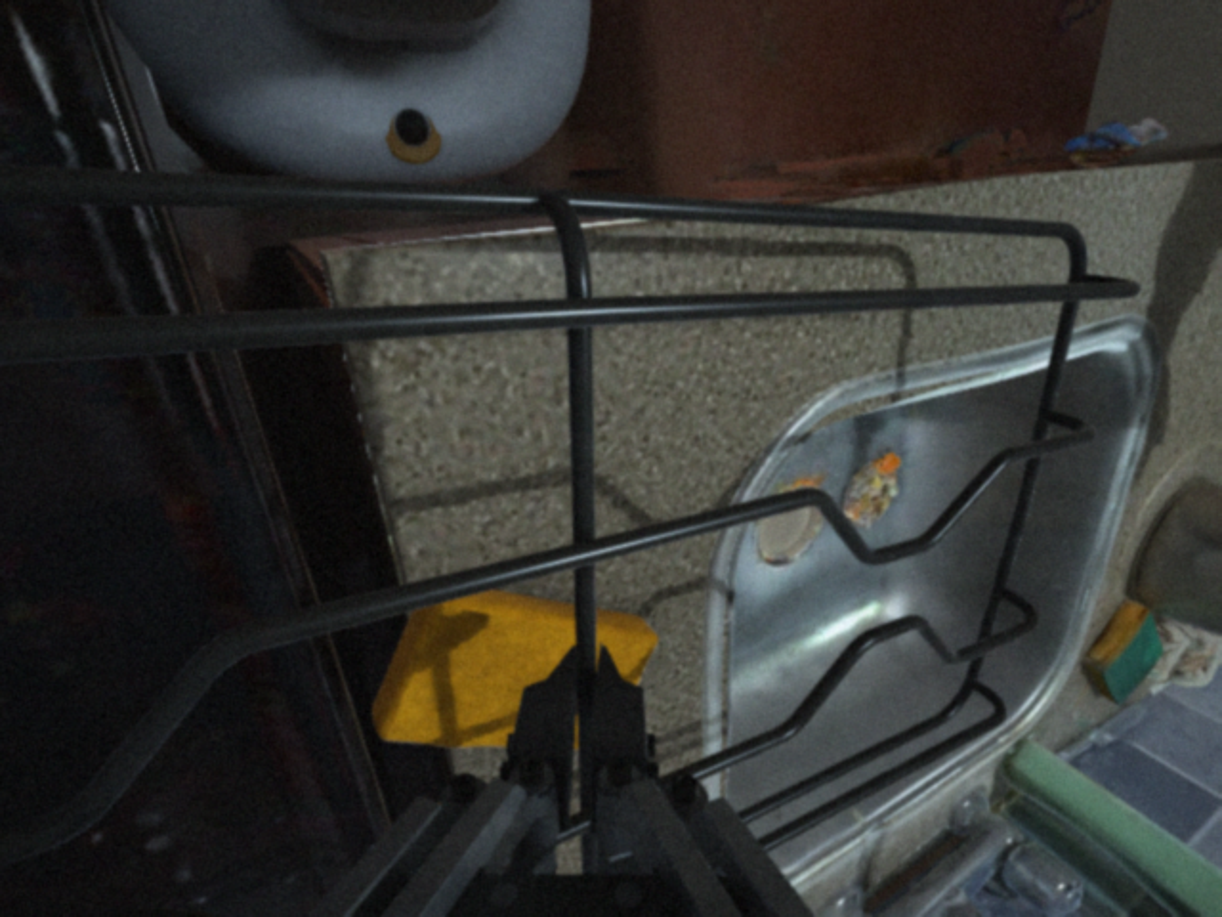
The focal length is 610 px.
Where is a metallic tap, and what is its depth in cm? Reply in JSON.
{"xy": [990, 854], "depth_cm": 52.8}
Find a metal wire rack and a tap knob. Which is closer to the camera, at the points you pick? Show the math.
Metal wire rack: at (44, 188), depth ≈ 10.2 cm
Tap knob: at (1032, 872), depth ≈ 50.8 cm
Compare the depths: 10.2 < 50.8
Closer to the camera: metal wire rack
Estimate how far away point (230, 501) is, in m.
0.21
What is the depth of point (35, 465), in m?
0.19
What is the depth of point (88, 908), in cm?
24.6
